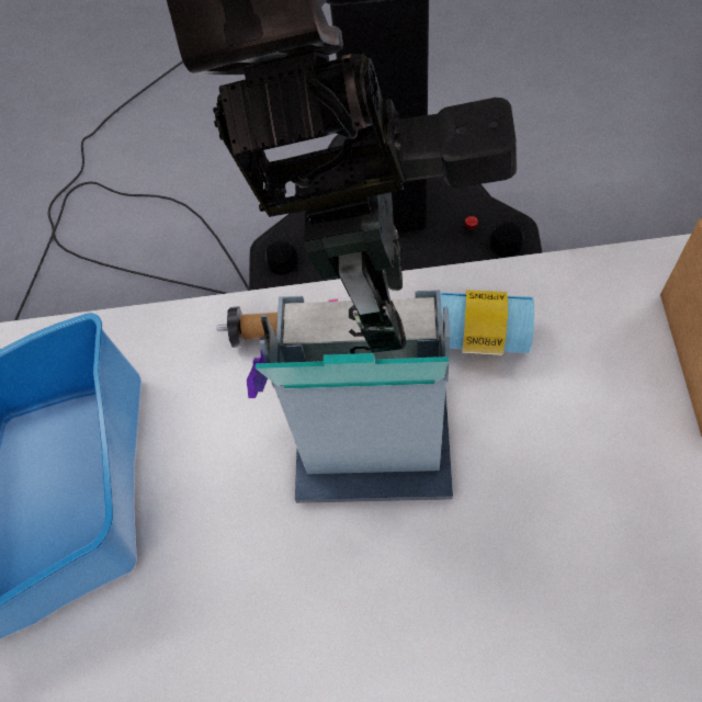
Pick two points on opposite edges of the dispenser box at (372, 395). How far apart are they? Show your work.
True span ≈ 15.1 cm
Edge pixels: (278, 398), (446, 394)
Apparent span = √((446 − 278)² + (398 − 394)²) = 168 px
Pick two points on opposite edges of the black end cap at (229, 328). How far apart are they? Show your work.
True span ≈ 4.3 cm
Edge pixels: (228, 309), (231, 344)
Apparent span = √((231 − 228)² + (344 − 309)²) = 35 px
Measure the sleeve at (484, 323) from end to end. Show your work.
True span ≈ 7.5 cm
Edge pixels: (483, 354), (487, 290)
Apparent span = √((487 − 483)² + (354 − 290)²) = 64 px
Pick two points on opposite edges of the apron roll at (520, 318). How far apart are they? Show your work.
True span ≈ 6.7 cm
Edge pixels: (517, 353), (522, 296)
Apparent span = √((522 − 517)² + (353 − 296)²) = 57 px
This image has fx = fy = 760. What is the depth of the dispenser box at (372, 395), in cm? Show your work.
Distance = focal length × true span ÷ apparent span = 760 × 15.1 ÷ 168 = 68.3 cm
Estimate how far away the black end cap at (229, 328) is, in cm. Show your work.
Distance = focal length × true span ÷ apparent span = 760 × 4.3 ÷ 35 = 93.4 cm
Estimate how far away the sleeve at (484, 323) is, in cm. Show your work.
Distance = focal length × true span ÷ apparent span = 760 × 7.5 ÷ 64 = 89.1 cm
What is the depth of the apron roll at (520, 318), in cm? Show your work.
Distance = focal length × true span ÷ apparent span = 760 × 6.7 ÷ 57 = 89.3 cm
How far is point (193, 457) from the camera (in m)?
0.896
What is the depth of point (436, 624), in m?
0.785
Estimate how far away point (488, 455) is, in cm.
86.9
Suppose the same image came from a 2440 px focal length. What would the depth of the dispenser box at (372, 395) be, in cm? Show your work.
Distance = focal length × true span ÷ apparent span = 2440 × 15.1 ÷ 168 = 219.3 cm
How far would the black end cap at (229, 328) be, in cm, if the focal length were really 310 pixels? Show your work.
Distance = focal length × true span ÷ apparent span = 310 × 4.3 ÷ 35 = 38.1 cm
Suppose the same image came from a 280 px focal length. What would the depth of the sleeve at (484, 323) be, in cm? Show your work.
Distance = focal length × true span ÷ apparent span = 280 × 7.5 ÷ 64 = 32.8 cm
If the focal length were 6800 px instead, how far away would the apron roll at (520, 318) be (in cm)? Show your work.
Distance = focal length × true span ÷ apparent span = 6800 × 6.7 ÷ 57 = 799.3 cm
